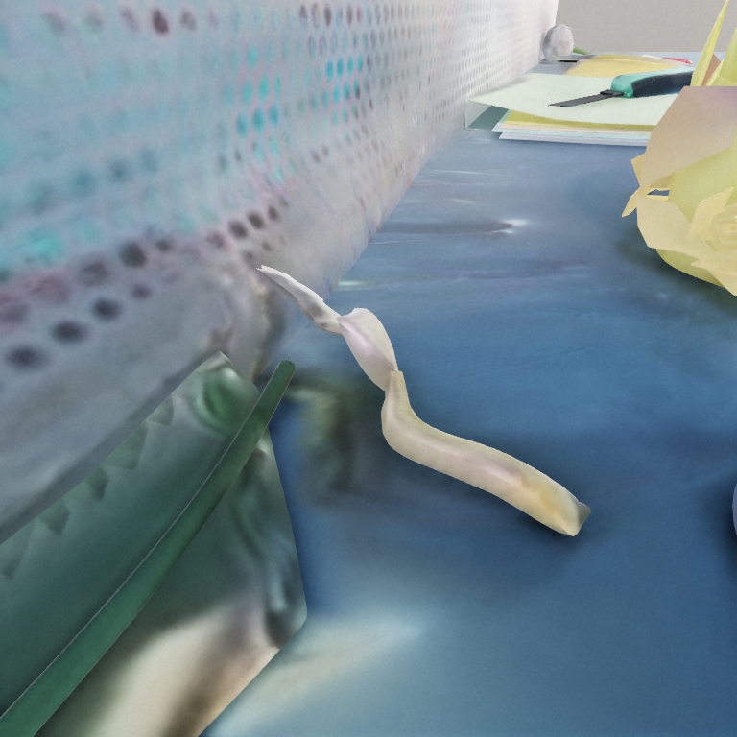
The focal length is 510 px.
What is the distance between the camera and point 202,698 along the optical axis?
3.17 inches

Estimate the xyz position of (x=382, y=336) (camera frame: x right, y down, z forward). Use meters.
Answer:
(0.004, -0.008, 0.130)

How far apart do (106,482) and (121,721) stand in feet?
0.132

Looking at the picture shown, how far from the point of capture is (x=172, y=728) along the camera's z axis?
0.254ft

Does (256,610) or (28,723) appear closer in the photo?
(28,723)

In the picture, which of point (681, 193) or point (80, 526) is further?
point (681, 193)

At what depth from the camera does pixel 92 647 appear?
0.248 feet

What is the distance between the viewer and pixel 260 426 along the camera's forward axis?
0.117m

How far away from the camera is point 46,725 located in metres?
0.071

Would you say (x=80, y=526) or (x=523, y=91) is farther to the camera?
(x=523, y=91)

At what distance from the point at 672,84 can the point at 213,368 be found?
0.588 metres

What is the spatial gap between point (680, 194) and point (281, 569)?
213mm

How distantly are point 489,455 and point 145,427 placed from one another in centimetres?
7.3

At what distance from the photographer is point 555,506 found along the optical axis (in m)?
0.101

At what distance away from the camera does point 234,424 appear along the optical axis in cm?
11.9

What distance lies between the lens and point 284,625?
0.090m

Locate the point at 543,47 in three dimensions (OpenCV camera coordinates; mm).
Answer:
(312, -572, 916)
